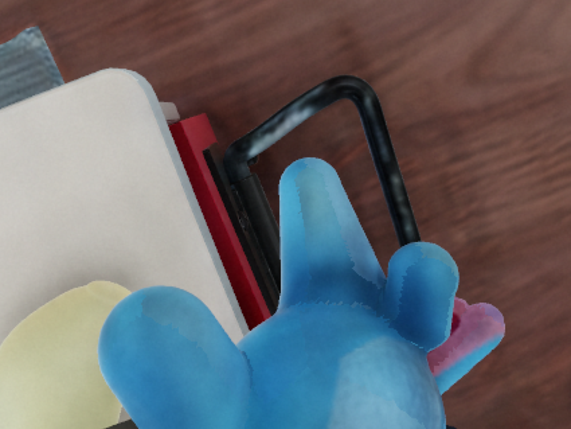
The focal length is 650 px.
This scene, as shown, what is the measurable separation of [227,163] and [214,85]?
0.054m

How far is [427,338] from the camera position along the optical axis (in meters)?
0.107

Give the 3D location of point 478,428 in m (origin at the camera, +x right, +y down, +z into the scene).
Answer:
(0.089, 0.099, 0.300)

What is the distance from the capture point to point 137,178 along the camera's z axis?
0.173m

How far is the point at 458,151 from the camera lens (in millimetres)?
278

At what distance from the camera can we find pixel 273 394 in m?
0.094

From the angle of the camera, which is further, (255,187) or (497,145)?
(497,145)

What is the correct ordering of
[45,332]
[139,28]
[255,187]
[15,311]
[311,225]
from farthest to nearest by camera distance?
[139,28], [255,187], [15,311], [45,332], [311,225]

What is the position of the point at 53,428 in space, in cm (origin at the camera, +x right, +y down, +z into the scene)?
(-5.7, 5.2, 15.3)

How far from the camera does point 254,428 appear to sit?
0.094 m

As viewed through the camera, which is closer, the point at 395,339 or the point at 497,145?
the point at 395,339

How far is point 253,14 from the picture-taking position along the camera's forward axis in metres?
0.266

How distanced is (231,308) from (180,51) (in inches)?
5.15

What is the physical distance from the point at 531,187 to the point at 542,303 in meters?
0.052

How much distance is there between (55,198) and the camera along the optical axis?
0.172 metres

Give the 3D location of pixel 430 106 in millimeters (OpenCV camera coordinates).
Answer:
(60, -44, 275)

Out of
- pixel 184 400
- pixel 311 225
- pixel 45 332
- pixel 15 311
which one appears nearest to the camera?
pixel 184 400

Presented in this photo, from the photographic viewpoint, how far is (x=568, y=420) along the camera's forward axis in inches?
11.83

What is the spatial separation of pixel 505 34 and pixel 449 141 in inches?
1.87

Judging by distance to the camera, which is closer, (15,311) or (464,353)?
(464,353)

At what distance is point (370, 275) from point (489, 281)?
19.1cm

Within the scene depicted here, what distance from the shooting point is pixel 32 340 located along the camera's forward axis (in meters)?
0.153
